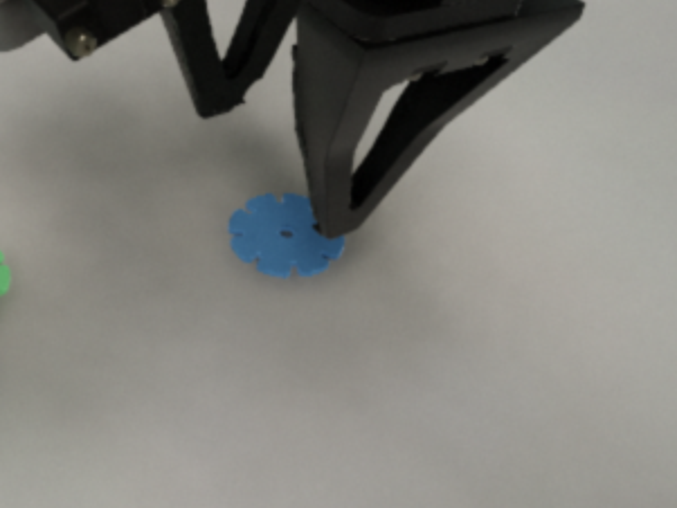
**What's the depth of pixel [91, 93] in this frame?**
~34.9 cm.

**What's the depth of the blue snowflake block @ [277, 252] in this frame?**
~30.7 cm.

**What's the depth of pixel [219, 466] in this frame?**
~25.8 cm.

